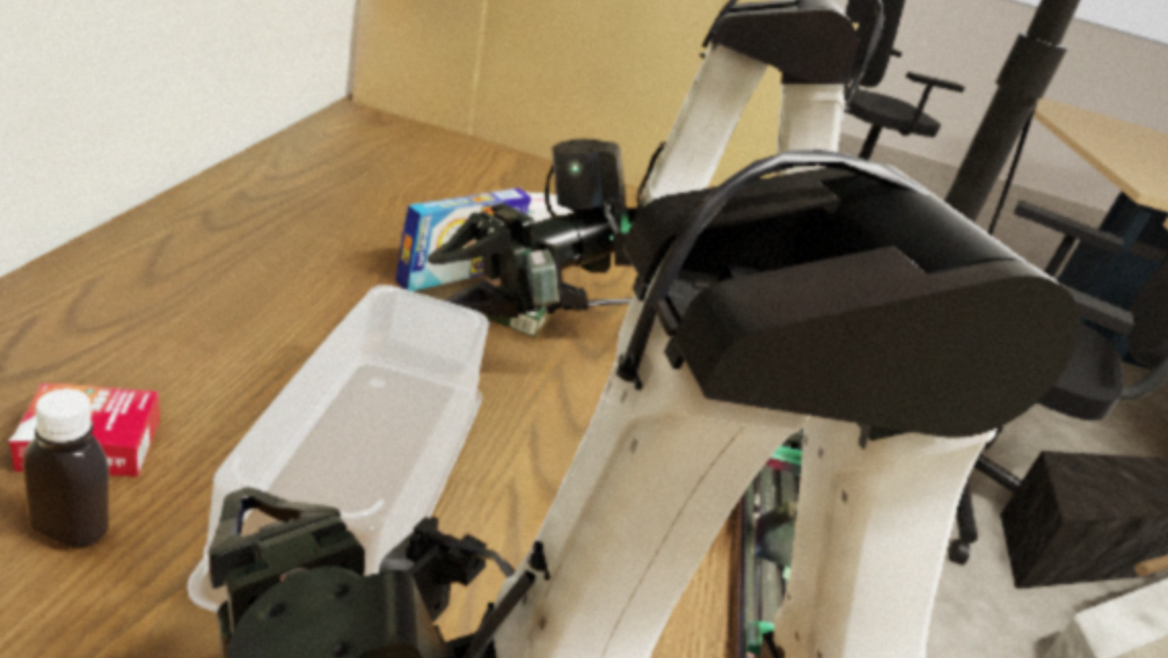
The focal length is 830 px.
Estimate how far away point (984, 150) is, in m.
0.541
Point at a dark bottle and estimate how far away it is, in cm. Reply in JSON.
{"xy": [70, 468], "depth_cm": 53.6}
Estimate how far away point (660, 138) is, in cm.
141.6
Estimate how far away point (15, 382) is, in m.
0.692
